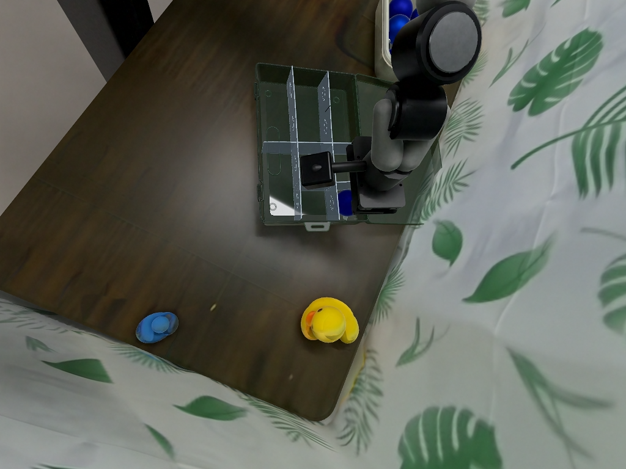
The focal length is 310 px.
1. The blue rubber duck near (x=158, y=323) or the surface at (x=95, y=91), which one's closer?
blue rubber duck near (x=158, y=323)
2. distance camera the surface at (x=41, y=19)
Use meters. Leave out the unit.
1.241
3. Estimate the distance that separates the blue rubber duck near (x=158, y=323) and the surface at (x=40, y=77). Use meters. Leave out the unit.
1.331
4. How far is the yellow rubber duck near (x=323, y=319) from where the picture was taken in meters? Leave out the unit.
0.483
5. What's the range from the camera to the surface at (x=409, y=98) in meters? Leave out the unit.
0.307
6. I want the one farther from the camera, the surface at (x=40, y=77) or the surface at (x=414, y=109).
surface at (x=40, y=77)
